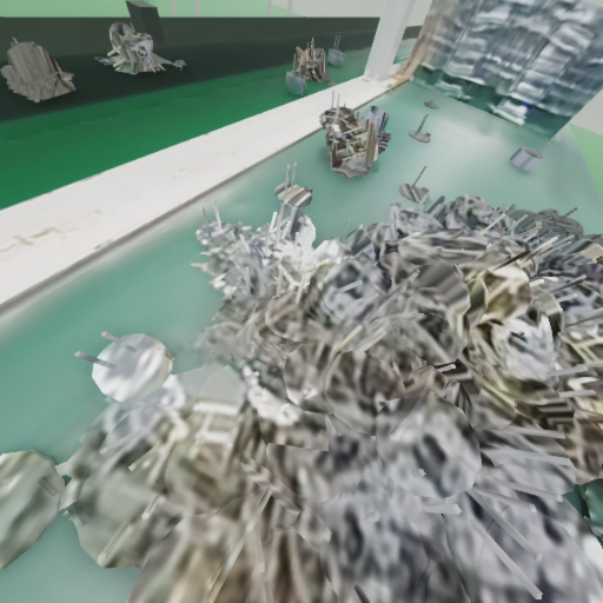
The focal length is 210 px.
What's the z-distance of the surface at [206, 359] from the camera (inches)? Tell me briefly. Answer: Around 3.2 inches.
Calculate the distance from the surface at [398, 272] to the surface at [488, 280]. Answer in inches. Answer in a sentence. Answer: They're about 1.3 inches apart.
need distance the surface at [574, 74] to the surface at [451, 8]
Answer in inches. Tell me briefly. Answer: About 7.4 inches, straight-line.
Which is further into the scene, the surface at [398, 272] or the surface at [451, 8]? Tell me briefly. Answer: Probably the surface at [451, 8].
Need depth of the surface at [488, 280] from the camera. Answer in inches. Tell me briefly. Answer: Somewhere near 3.0 inches.
